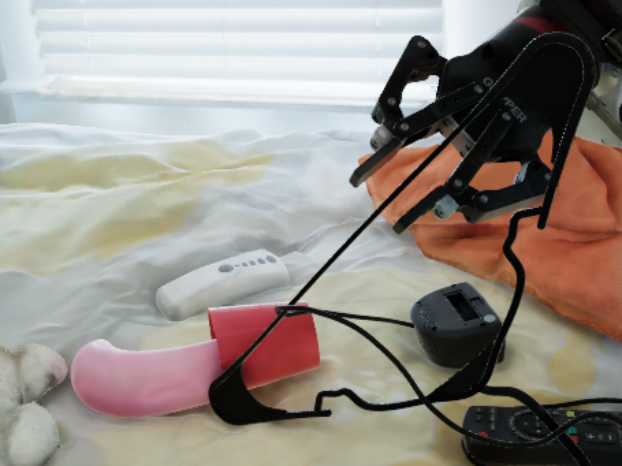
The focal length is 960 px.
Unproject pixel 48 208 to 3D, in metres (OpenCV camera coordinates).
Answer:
(-0.323, -0.030, 1.177)

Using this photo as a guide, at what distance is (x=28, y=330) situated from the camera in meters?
0.93

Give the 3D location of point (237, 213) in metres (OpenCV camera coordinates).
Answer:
(-0.087, -0.023, 1.134)

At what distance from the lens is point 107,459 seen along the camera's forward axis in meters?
0.71

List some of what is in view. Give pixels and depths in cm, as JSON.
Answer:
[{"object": "white remote", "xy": [235, 275], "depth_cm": 97.3}]

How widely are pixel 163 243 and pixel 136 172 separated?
179 millimetres

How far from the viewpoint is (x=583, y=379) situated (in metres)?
0.78

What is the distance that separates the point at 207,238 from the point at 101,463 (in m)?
0.41

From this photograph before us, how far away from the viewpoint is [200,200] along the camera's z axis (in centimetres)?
113.5

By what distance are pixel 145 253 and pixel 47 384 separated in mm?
264

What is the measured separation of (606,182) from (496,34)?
1.336 ft

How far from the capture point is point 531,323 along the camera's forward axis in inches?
34.09

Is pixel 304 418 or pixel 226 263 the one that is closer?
pixel 304 418

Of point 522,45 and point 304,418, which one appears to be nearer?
point 522,45

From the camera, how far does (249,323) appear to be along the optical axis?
30.65 inches

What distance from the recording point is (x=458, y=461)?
27.12 inches

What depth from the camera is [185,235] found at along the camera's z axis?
42.88 inches

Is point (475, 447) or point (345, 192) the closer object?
point (475, 447)
